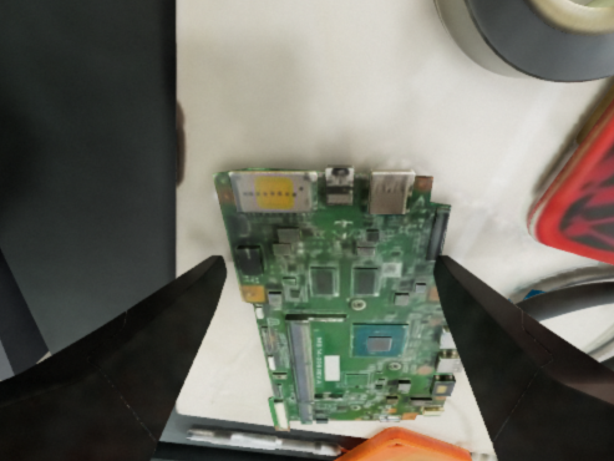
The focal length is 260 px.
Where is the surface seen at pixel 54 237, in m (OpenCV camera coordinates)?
(-0.112, 0.001, 0.139)

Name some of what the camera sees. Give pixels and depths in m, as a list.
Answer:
- green circuit board (336, 238): 0.105 m
- silver rod (234, 439): 0.231 m

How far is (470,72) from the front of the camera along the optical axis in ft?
0.224

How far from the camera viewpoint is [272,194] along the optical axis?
0.311 feet

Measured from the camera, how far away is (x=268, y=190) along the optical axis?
3.70 inches

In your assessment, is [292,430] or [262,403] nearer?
[262,403]

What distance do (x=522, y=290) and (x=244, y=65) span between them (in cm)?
14.6

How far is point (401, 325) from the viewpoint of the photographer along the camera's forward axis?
0.421 feet

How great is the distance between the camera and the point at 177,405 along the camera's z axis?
19.7 centimetres

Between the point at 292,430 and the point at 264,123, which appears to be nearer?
the point at 264,123

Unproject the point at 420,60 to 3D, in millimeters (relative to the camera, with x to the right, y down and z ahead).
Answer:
(34, -50, 69)

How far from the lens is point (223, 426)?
0.236m

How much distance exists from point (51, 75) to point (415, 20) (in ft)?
0.389

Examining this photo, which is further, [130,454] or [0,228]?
[0,228]

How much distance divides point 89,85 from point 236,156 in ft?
0.180

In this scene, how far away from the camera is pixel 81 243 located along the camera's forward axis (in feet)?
0.456

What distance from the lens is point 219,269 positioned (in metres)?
0.111

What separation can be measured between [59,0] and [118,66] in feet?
0.067
